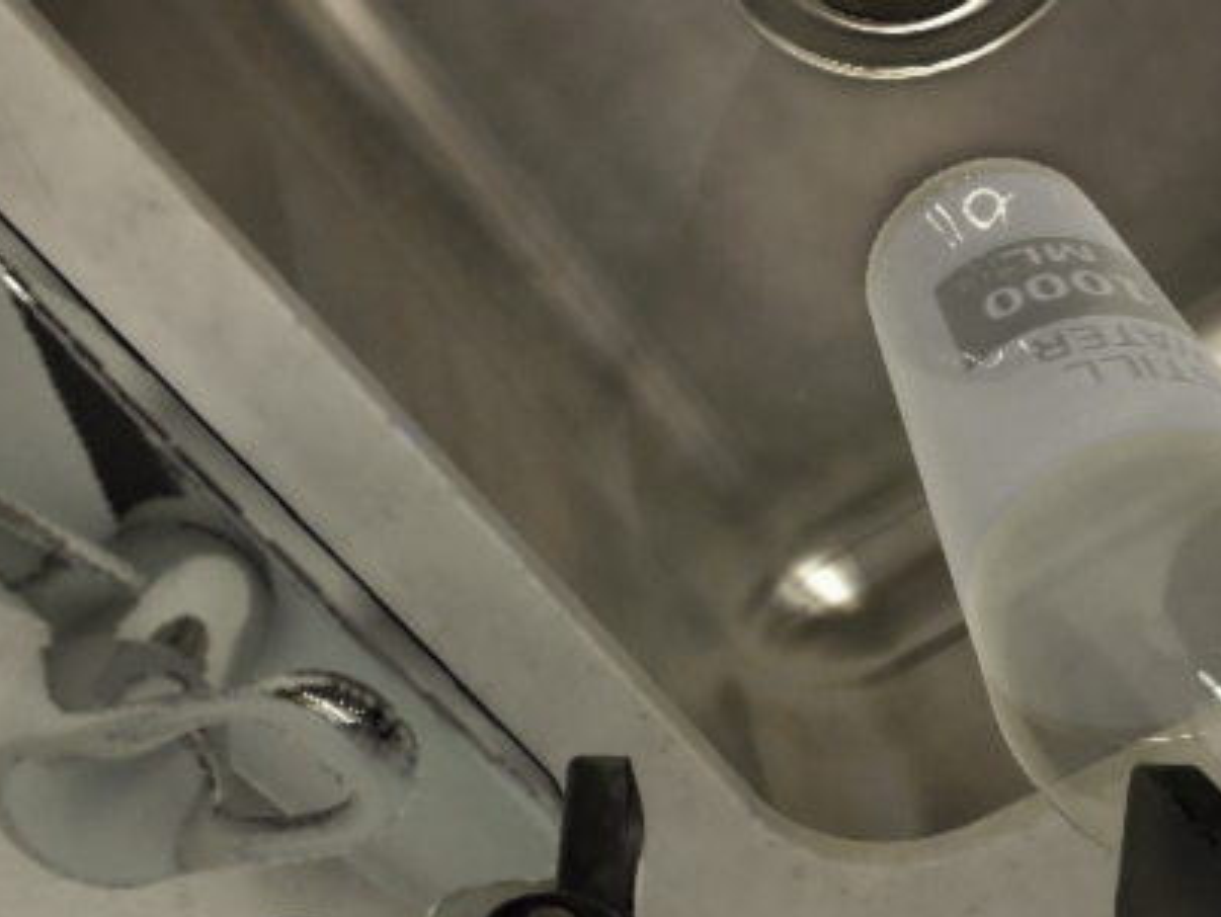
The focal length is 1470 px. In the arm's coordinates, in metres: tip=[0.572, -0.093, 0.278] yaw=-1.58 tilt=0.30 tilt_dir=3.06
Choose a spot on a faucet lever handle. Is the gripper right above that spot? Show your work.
Faucet lever handle: pixel (86, 745)
Where the gripper would land: (736, 87)
Gap right in the picture ≈ -0.116 m
Gap up in the picture ≈ -0.036 m
Picture right, in the arm's axes = (cos(yaw), sin(yaw)) = (cos(-1.58), sin(-1.58)) = (-0.009, -1.000)
Picture up, in the arm's axes = (-sin(yaw), cos(yaw)) = (1.000, -0.009)
Move = gap right × picture right + gap up × picture up = -0.116 × (-0.009, -1.000) + (-0.036) × (1.000, -0.009) = (-0.035, 0.116) m
Target = tip + move = (0.572, -0.093) + (-0.035, 0.116) = (0.537, 0.023) m
Length of the move = √((-0.035)² + 0.116²) = 0.121 m
Lined up (within 0.02 m)? 0.121 ≥ 0.02, so no
